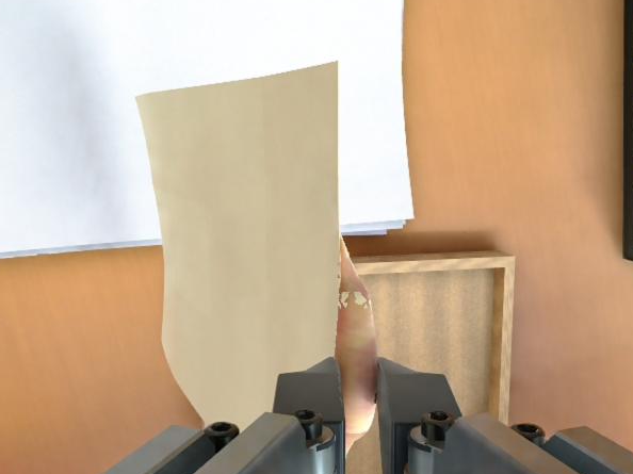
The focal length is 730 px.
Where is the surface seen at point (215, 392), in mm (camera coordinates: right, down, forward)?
(-43, 66, 309)

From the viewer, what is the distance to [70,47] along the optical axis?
0.454 meters

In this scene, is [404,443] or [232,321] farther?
[232,321]

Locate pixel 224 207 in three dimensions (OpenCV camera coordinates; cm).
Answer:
(-3.6, -1.2, 28.4)

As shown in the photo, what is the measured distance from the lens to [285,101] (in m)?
0.216

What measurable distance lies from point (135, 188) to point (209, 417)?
20.2 centimetres

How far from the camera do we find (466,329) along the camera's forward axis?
0.558 meters

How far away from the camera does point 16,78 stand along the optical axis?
1.466 feet

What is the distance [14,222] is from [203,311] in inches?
7.48

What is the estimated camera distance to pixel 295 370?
0.223 metres

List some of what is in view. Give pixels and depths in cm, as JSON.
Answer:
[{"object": "wooden tray wall", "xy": [499, 337], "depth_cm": 55.1}]

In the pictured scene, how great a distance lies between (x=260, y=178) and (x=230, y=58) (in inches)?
10.17

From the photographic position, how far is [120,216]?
47.1 cm

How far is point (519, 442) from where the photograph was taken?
0.095m

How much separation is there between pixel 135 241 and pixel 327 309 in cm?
30.6

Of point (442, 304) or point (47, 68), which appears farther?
point (442, 304)

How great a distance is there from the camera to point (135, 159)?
1.551ft

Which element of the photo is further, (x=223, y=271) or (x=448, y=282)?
(x=448, y=282)
